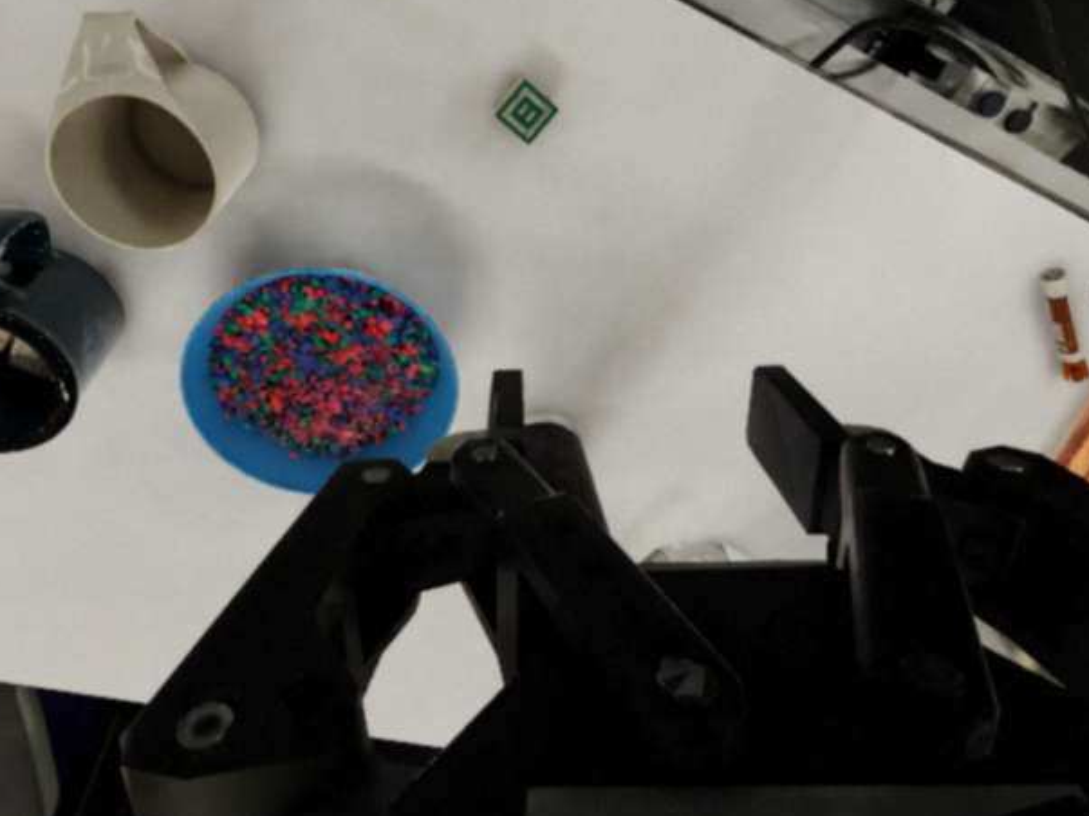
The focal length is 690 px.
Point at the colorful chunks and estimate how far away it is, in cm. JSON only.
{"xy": [400, 324], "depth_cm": 45.2}
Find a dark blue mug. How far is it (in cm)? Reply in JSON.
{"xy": [55, 284], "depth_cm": 42.2}
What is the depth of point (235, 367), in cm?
45.5
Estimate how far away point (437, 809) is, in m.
0.066
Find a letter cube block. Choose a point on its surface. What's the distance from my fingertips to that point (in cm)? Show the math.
Where the fingertips would meet: at (634, 398), depth ≈ 17.1 cm
Letter cube block: at (519, 98), depth ≈ 41.4 cm
Ahead = object depth - fingertip depth = 41.4 - 17.1 = 24.3 cm
Right of the fingertips ≈ -2.9 cm
Down from the fingertips ≈ -15.3 cm
Straight-line distance = √(ahead² + right² + down²) = √(24.3² + (-2.9)² + (-15.3)²) = 28.9 cm
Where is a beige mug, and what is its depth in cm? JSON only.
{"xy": [120, 103], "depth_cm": 39.6}
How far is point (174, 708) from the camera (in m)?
0.073
